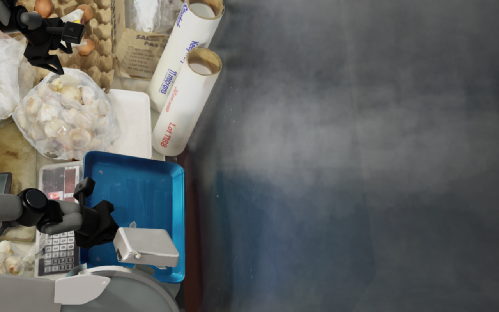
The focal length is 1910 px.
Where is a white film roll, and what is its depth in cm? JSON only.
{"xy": [198, 64], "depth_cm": 434.9}
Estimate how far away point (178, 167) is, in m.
4.342
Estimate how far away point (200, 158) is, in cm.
439.3
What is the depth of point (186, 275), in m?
4.394
